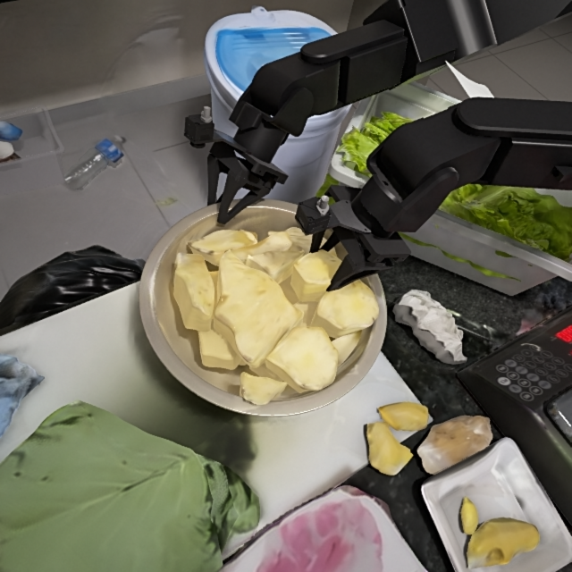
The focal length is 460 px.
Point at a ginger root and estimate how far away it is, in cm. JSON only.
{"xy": [439, 449], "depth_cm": 58.4}
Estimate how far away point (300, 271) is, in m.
0.54
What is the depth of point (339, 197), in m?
0.50
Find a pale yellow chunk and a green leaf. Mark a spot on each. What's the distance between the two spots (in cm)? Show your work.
Pale yellow chunk: pixel (303, 281), depth ≈ 53.7 cm
Green leaf: pixel (222, 503), depth ≈ 51.6 cm
Offset across the image ≈ 26.8 cm
Depth offset = 53.7 - 51.6 = 2.1 cm
Total distance = √(offset across the image² + depth offset²) = √(26.8² + 2.1²) = 26.9 cm
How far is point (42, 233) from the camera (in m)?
1.81
